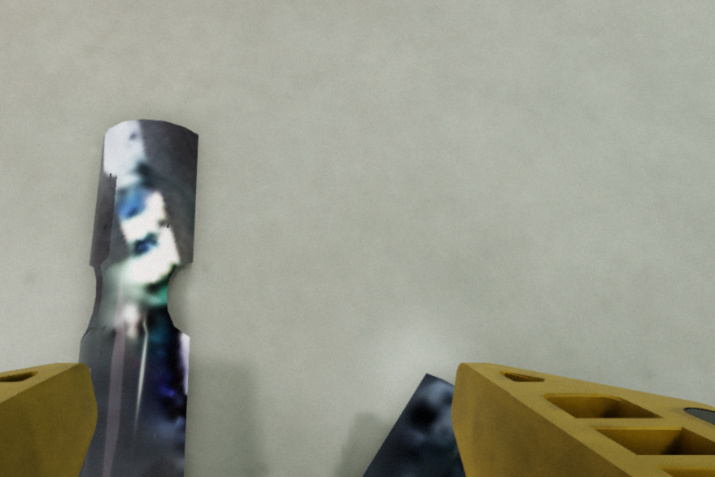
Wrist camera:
Q1. Exercise: find the lateral displacement from the fingertips to the black plastic component @ (132, 467). Measure in inches. Digits only. Count right as positive.
A1. -1.6

Q2. I need the distance between the fingertips and pixel (121, 435). Measure in inches. Digits only.
A2. 2.4

Q3. Give me the side offset to pixel (451, 461), measured from the fingertips. Measure in inches. Digits only. Use signs: + is right.
A3. +1.8

Q4. camera view, up or down, to get the fingers pointed at the black plastic component @ (132, 467)
A4. down

Q5. How far must the jaws travel forward to reach the level of the black plastic component @ (132, 467), in inches? Digits only.
A5. 0.8

Q6. Moving forward 2 inches along where it's aimed, does the hand stay short of pixel (451, 461)? True or false?
A6. False.

